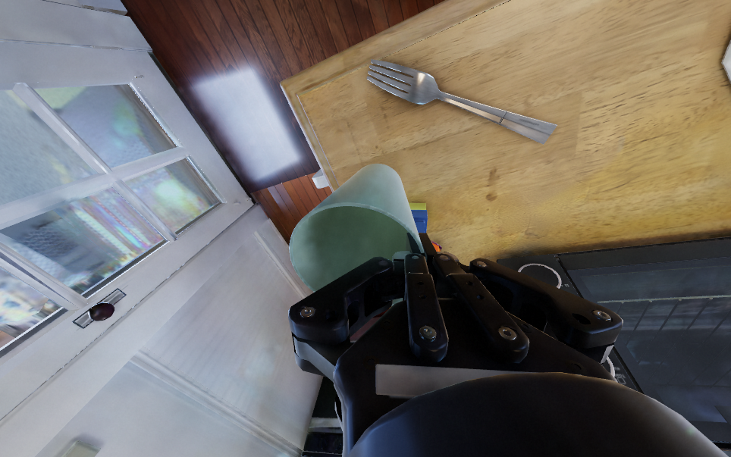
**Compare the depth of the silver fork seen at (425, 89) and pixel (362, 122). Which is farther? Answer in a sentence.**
Pixel (362, 122) is further.

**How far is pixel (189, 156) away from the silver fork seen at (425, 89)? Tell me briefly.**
1335 mm or so.

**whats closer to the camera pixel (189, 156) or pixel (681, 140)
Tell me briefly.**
Looks like pixel (681, 140).

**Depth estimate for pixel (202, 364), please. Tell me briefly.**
Estimated at 1021 mm.

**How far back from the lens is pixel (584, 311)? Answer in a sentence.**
It's about 85 mm away.

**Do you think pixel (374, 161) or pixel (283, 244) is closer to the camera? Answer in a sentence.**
The closer one is pixel (374, 161).

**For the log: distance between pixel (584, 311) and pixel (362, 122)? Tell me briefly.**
roughly 252 mm

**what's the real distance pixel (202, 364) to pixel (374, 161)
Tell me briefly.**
Close to 1223 mm.

